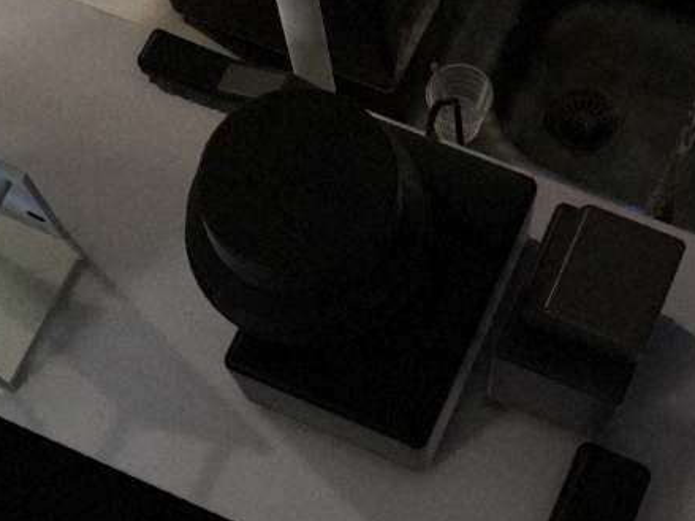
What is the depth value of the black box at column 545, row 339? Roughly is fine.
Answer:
about 90 cm
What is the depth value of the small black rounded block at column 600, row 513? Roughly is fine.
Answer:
about 95 cm
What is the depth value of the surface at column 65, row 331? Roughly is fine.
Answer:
about 108 cm
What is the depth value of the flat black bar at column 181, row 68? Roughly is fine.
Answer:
about 113 cm
